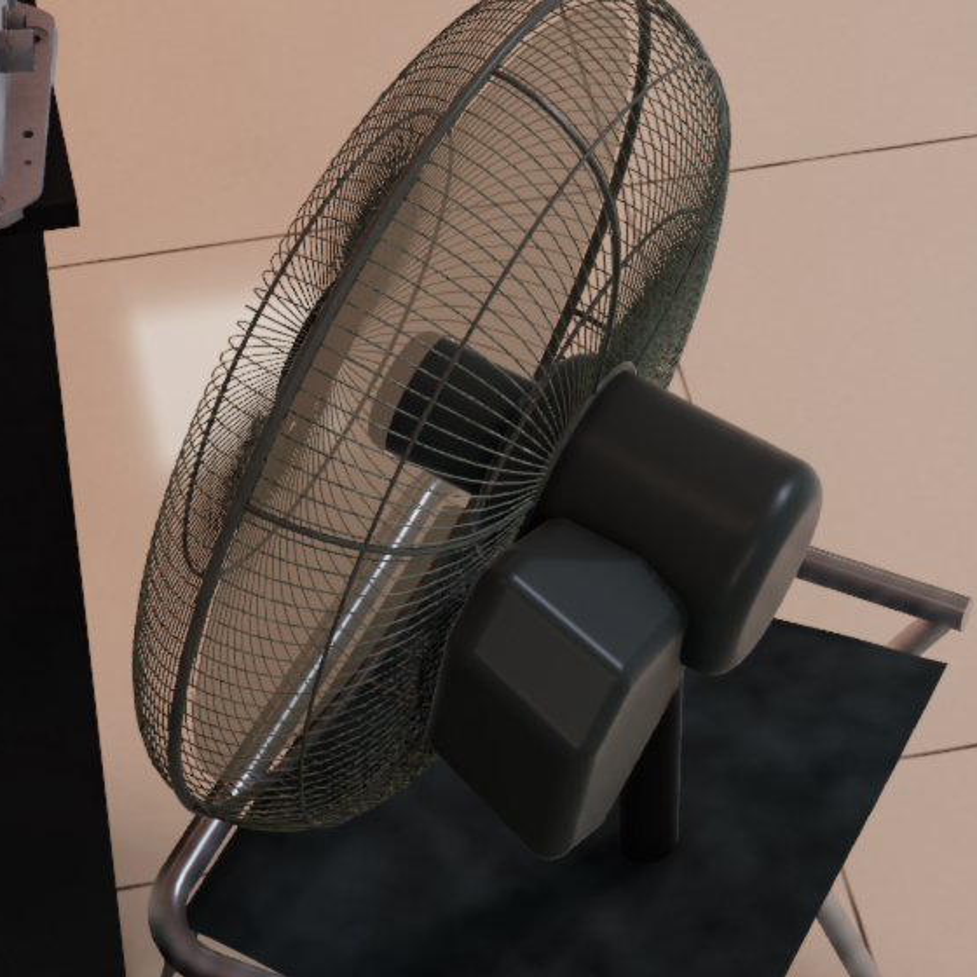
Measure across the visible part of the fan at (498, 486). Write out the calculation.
Physical size ≈ 43.9 cm
Edge pixels: (350, 819), (698, 38)
Size in pixels = sqrt((698 - 350)^2 + (819 - 38)^2) = 855 px
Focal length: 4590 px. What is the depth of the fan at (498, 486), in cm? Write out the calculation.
Distance = focal length * physical size / size in pixels = 4590 * 43.9 / 855 = 235.7 cm
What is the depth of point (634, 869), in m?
2.573
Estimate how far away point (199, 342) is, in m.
3.435
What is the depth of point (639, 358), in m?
2.411
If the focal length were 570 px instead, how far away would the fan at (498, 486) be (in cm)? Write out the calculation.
Distance = focal length * physical size / size in pixels = 570 * 43.9 / 855 = 29.3 cm
